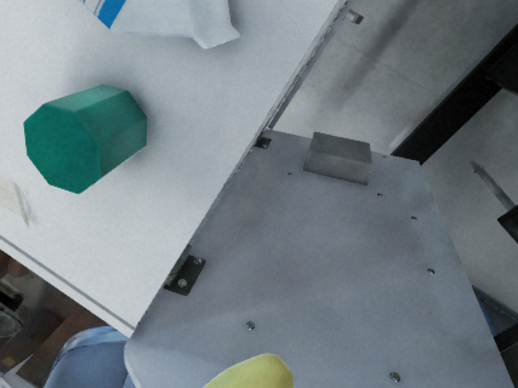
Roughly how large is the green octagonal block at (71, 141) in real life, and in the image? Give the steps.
True size ≈ 5.2 cm
Edge pixels: (36, 167), (133, 97)
Size in pixels = √((133 - 36)² + (167 - 97)²) = 120 px
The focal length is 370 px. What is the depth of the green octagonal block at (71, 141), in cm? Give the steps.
Distance from the camera = focal length · true size / size in pixels = 370 · 5.2 / 120 = 16.0 cm
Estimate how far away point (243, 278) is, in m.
0.31
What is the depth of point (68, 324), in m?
1.36
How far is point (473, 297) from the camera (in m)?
0.32
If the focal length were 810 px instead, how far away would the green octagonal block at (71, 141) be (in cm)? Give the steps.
Distance from the camera = focal length · true size / size in pixels = 810 · 5.2 / 120 = 35.1 cm
